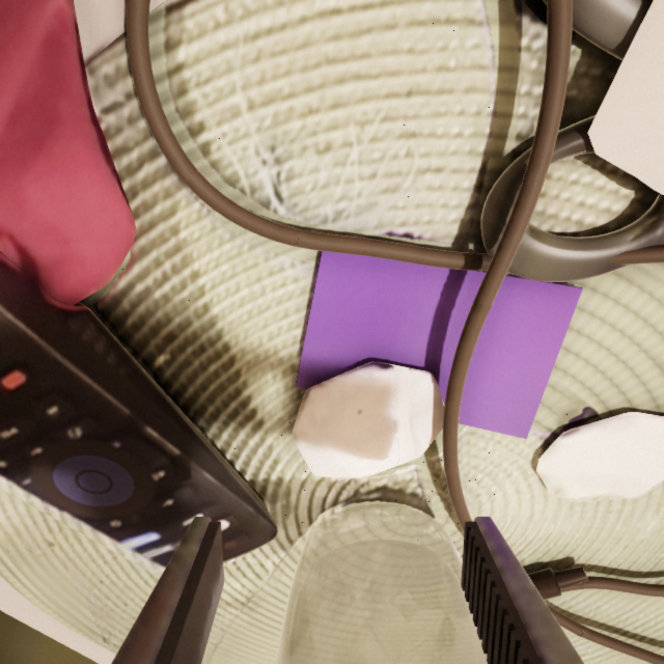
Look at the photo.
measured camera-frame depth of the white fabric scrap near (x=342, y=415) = 18.7 centimetres
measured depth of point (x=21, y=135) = 13.3 centimetres
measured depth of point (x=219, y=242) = 16.4 centimetres
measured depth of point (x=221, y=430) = 20.4 centimetres
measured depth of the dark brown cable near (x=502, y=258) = 14.3 centimetres
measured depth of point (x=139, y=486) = 19.0 centimetres
